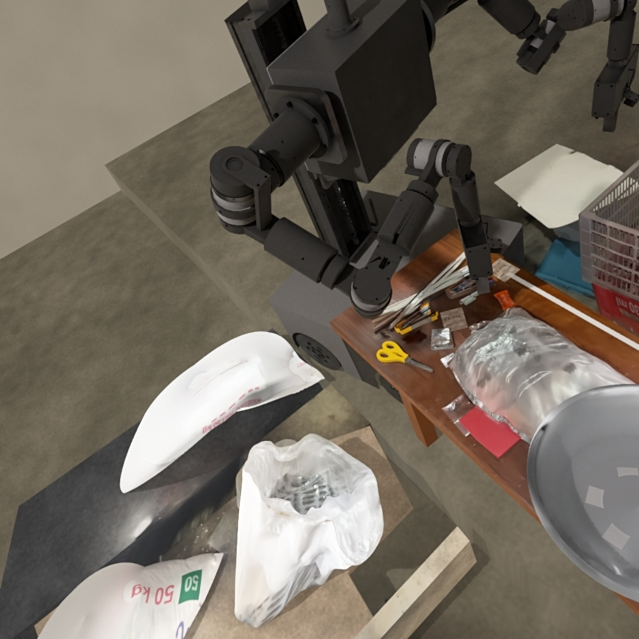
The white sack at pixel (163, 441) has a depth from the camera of one hundred fifty centimetres.
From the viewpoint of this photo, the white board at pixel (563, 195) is one hundred fifty-eight centimetres away.
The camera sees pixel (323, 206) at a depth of one hundred forty-two centimetres.
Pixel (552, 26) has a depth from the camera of one hundred twenty-nine centimetres.
